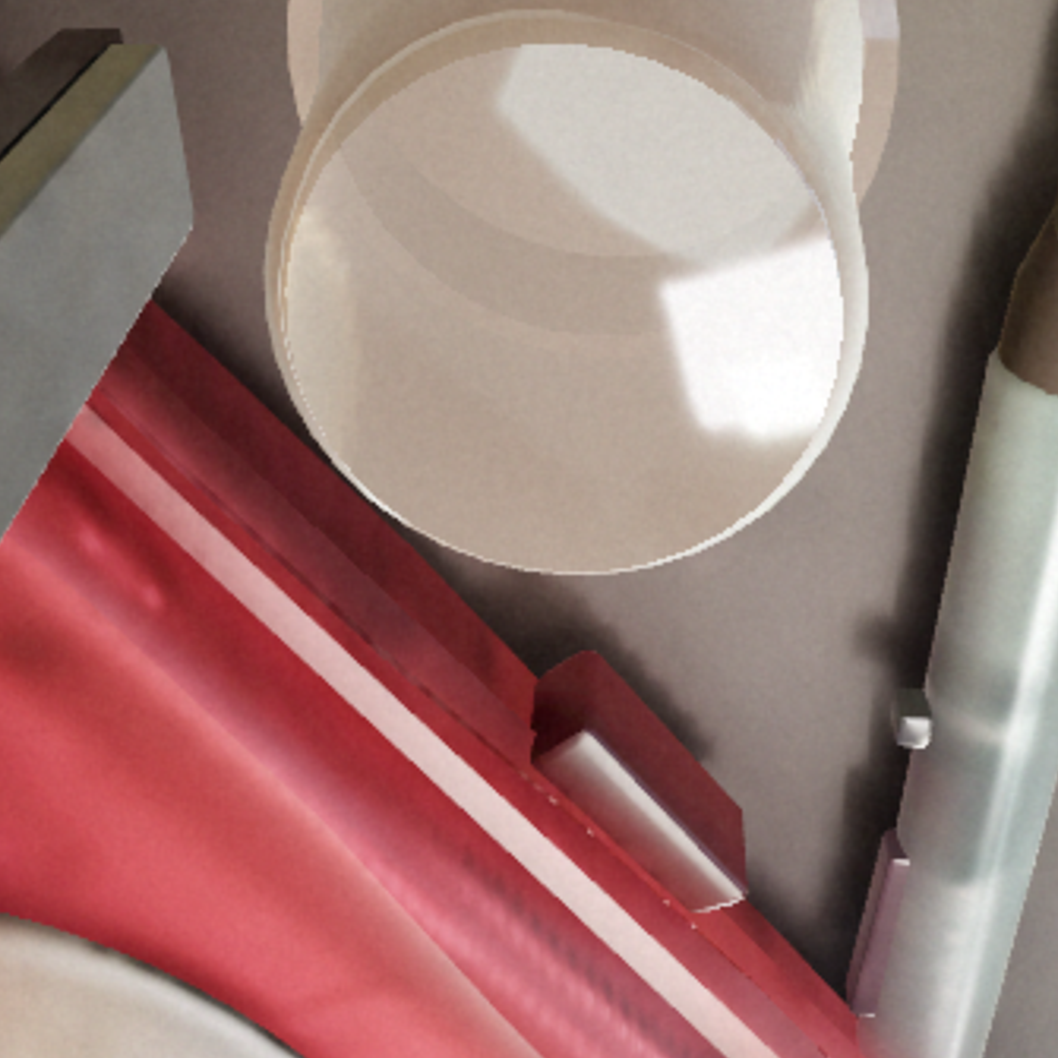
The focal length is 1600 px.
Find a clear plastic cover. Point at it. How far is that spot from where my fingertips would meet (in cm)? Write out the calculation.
Where the fingertips would meet: pixel (620, 126), depth ≈ 9.5 cm
Clear plastic cover: pixel (661, 342), depth ≈ 7.8 cm
Forward = object depth − fingertip depth = 7.8 − 9.5 = -1.7 cm
Right of the fingertips ≈ 0.1 cm
Down from the fingertips ≈ 1.5 cm
Straight-line distance = √(forward² + right² + down²) = √((-1.7)² + 0.1² + 1.5²) = 2.3 cm
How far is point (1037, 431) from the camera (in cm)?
14.0
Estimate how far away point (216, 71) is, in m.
0.141
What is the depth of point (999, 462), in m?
0.144
